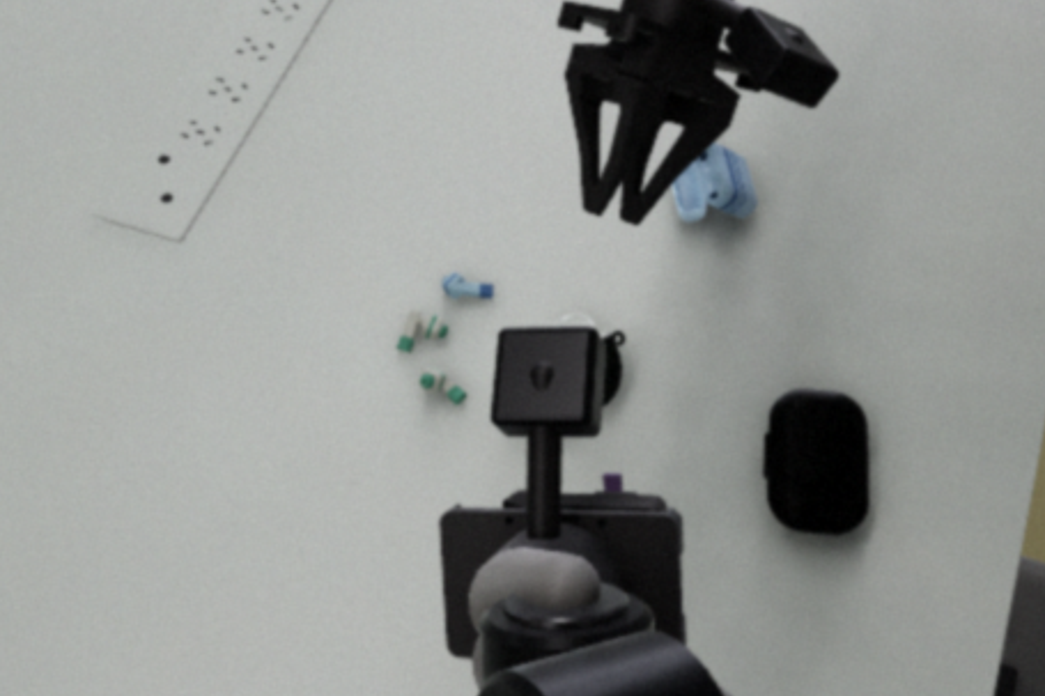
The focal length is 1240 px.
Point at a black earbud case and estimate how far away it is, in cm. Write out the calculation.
Location: (807, 428)
Opposite edges: (762, 461), (870, 461)
Span in the image = 870 − 762 = 108 px
Physical span ≈ 6.2 cm
Depth = focal length × physical span / span in the image = 1240 × 6.2 / 108 = 71.2 cm
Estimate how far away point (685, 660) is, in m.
0.353
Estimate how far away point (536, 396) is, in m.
0.490
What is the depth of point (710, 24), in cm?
64.1
